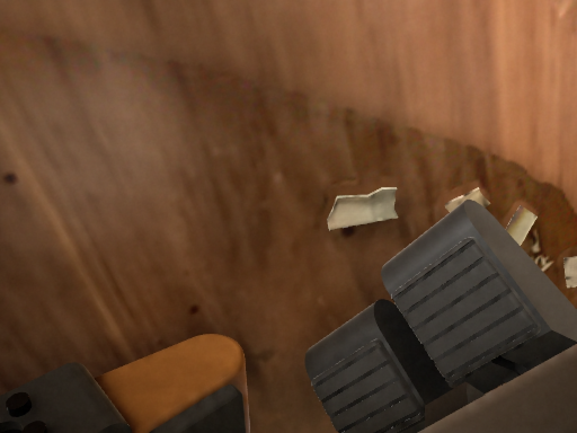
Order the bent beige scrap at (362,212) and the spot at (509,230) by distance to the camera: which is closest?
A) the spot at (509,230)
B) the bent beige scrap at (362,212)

B

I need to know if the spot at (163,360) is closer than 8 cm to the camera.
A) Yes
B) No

B

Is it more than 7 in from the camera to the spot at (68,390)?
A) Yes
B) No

B

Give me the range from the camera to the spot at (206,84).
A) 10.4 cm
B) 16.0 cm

A

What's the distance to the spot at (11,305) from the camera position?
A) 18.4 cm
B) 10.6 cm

B

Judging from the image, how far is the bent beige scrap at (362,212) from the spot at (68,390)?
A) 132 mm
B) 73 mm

B

